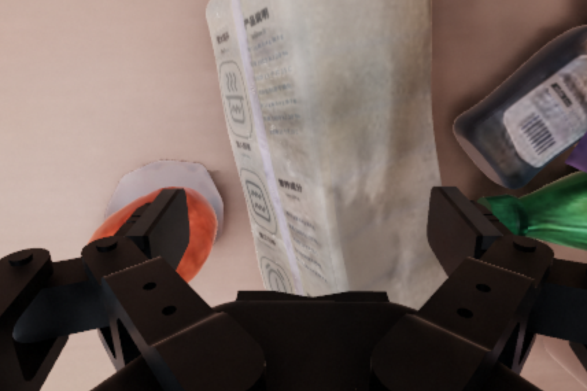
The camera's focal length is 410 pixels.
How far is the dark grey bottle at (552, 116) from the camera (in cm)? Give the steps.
Physical size ≈ 5.9 cm
Endpoints: (515, 71), (575, 143)
Apparent size = √((575 − 515)² + (143 − 71)²) = 94 px
Depth = focal length × physical size / apparent size = 410 × 5.9 / 94 = 25.7 cm
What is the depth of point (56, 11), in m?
0.27
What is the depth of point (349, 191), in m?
0.19
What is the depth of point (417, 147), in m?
0.21
